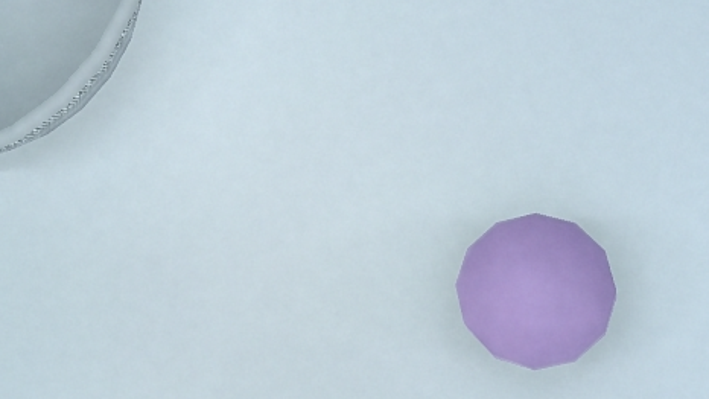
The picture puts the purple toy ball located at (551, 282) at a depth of 19 cm.
